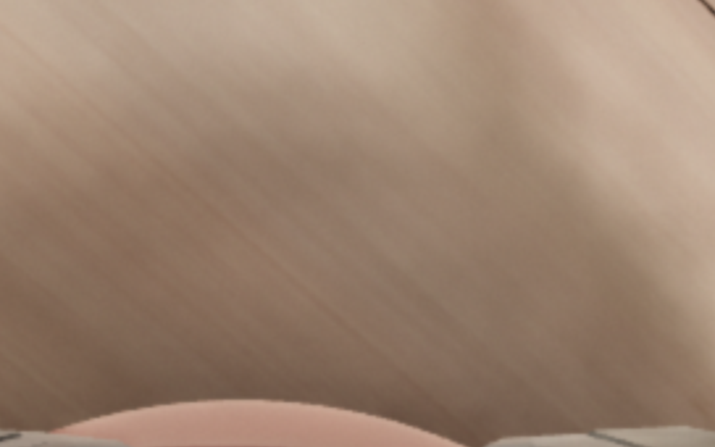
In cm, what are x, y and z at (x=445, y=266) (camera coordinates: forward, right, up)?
(21.8, 1.2, -0.6)

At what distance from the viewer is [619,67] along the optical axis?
0.208 metres

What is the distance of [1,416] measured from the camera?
22.6 centimetres

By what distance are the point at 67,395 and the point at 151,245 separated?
1.01 inches

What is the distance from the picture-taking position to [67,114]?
20.9cm

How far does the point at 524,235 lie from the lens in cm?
21.6

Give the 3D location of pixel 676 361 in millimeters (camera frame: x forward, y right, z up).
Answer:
(224, 44, -19)

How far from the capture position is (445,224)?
21.6 cm

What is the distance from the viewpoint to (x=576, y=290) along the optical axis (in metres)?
0.220

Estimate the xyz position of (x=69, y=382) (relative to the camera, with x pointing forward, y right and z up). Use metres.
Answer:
(0.224, -0.039, -0.022)

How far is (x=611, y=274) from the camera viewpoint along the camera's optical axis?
219 millimetres

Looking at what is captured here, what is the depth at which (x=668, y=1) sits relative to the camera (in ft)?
0.670

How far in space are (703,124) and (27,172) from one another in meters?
0.088

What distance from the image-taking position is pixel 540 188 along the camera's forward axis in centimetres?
21.4
